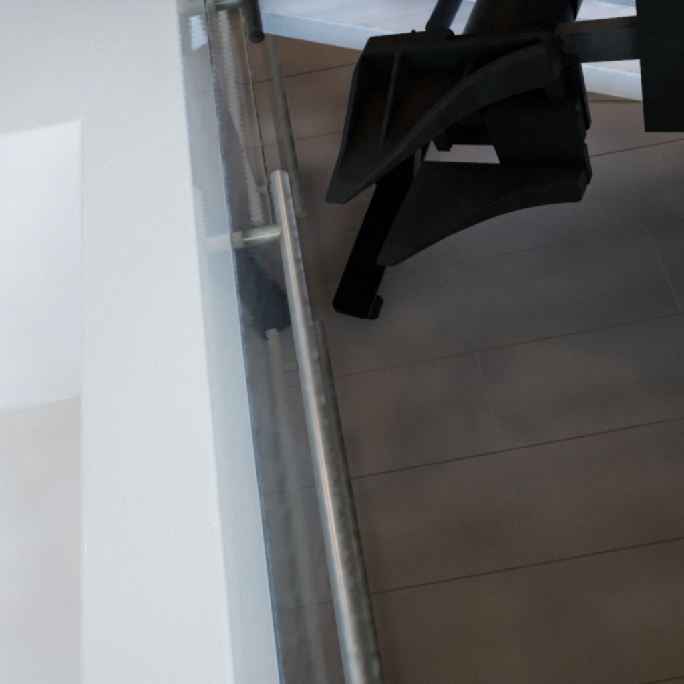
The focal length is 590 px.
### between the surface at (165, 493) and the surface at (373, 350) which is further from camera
The surface at (373, 350)

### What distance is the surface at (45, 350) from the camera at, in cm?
33.6 centimeters

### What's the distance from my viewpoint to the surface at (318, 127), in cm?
136.6 centimeters

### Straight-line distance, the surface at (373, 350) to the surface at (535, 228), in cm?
43.2 centimeters

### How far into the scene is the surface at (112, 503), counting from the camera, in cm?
20.6 centimeters

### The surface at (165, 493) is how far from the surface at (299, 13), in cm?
46.4 centimeters

